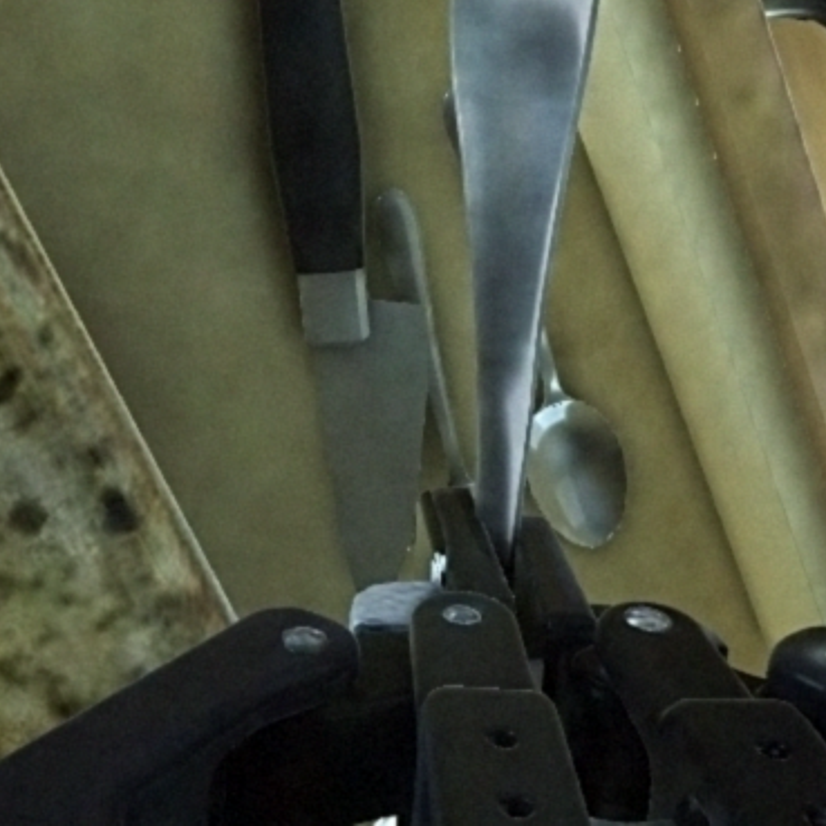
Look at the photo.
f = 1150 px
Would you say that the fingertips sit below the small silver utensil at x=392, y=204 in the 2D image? yes
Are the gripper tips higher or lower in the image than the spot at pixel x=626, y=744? higher
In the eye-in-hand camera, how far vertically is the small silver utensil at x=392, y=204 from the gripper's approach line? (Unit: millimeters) up 23
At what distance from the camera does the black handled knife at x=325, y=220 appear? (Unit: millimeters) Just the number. 342
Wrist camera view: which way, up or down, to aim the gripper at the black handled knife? up
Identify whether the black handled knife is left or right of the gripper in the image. left
